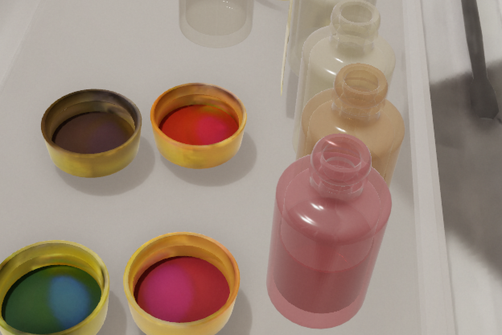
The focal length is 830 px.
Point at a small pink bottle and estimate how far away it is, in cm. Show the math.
Position in the image: (317, 212)
Edge pixels: (271, 224), (383, 237)
Span in the image = √((383 − 271)² + (237 − 224)²) = 113 px
Real span ≈ 2.5 cm
Distance from the camera = focal length × real span / span in the image = 830 × 2.5 / 113 = 18.4 cm
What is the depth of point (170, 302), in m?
0.194
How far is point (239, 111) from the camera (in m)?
0.235
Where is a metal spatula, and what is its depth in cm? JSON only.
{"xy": [484, 101], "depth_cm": 25.8}
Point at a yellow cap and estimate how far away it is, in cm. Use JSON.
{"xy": [59, 275], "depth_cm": 19.7}
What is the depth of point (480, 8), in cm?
30.1
